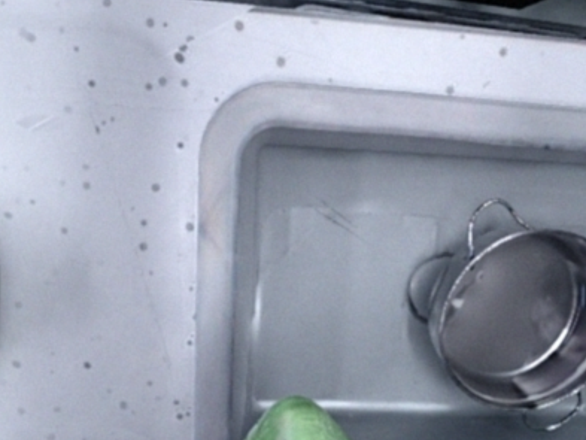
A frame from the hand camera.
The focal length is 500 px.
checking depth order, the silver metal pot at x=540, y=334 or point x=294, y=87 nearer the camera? point x=294, y=87
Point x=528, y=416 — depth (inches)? 11
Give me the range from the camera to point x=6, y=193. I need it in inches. 7
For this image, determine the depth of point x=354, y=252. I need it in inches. 10
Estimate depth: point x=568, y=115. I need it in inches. 7
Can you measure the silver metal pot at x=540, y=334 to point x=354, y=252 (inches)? 5
